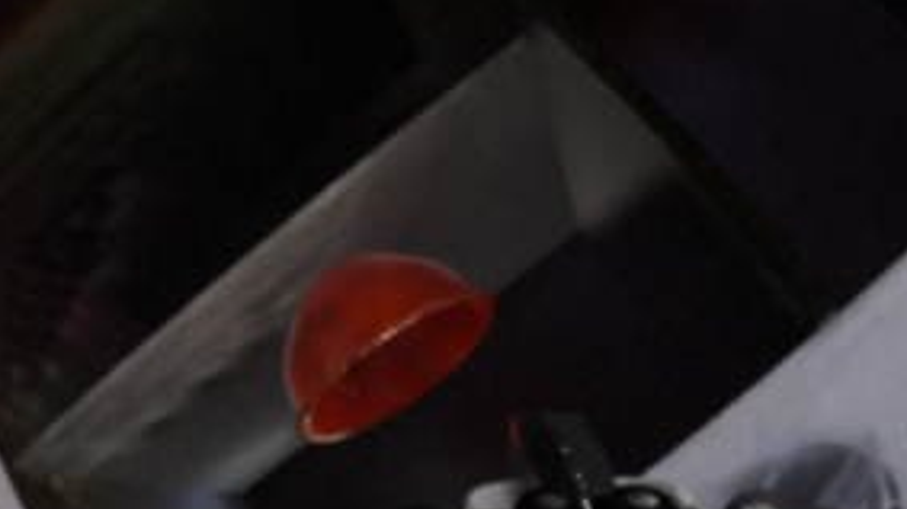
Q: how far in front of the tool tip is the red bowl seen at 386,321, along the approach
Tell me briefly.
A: About 18.0 centimeters.
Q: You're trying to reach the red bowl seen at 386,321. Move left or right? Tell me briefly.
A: From what I can see, left.
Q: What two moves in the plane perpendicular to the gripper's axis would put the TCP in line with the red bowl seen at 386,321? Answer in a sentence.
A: Go 3.0 centimeters left and 2.0 centimeters down.
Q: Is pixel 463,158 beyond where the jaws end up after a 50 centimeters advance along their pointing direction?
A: no
